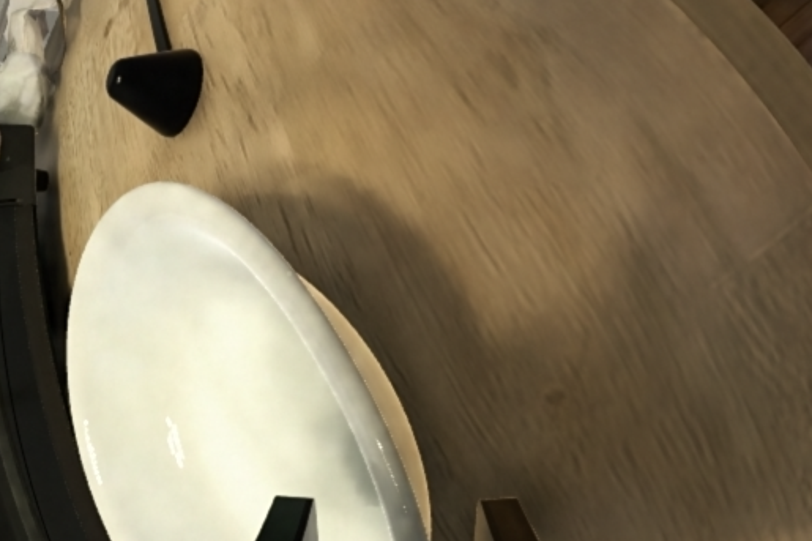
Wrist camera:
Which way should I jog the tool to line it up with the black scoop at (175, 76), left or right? left
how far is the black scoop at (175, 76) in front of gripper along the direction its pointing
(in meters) 0.068 meters
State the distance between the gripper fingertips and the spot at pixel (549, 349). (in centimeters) 4.6 centimeters
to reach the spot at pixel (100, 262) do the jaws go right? no
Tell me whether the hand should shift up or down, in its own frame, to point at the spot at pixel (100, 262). up
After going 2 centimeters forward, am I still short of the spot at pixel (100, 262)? yes
